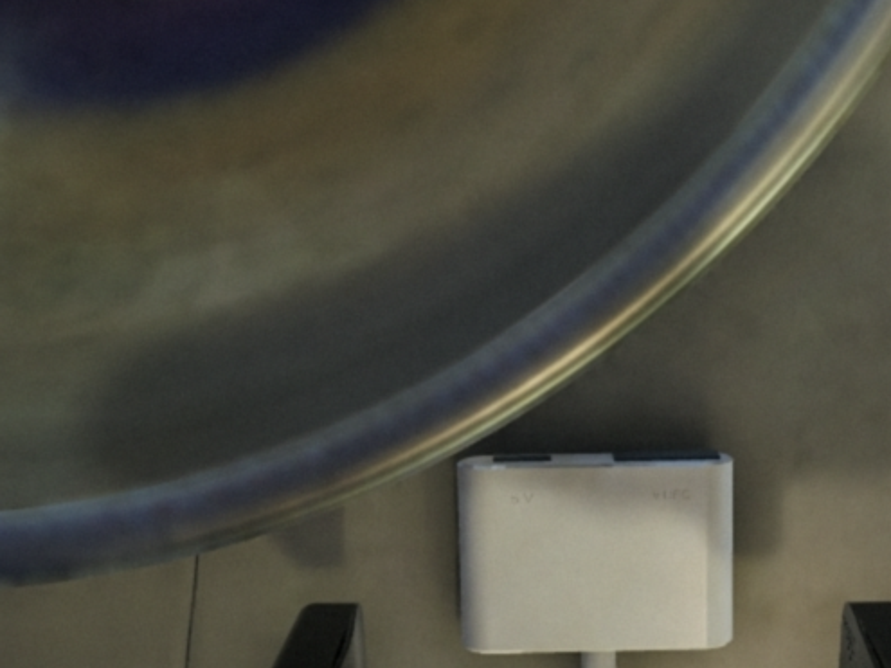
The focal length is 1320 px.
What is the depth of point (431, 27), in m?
0.168
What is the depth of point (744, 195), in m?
0.106
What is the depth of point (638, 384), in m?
0.184
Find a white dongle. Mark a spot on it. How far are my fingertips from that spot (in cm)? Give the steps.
Where the fingertips would meet: at (601, 661), depth ≈ 15.7 cm
White dongle: at (614, 559), depth ≈ 17.8 cm
Forward = object depth - fingertip depth = 17.8 - 15.7 = 2.1 cm
Right of the fingertips ≈ 0.2 cm
Down from the fingertips ≈ -0.9 cm
Distance = √(forward² + right² + down²) = √(2.1² + 0.2² + (-0.9)²) = 2.3 cm
